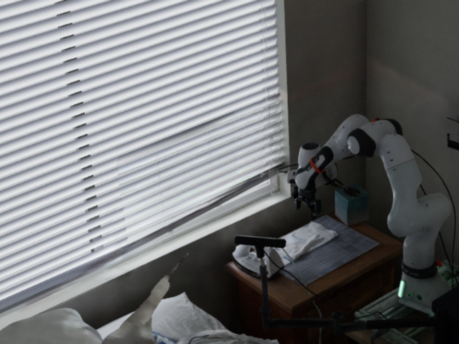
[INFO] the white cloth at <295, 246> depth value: 4.44 meters
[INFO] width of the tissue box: 0.15 meters
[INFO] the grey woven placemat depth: 4.39 meters
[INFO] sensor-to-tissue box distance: 4.54 meters
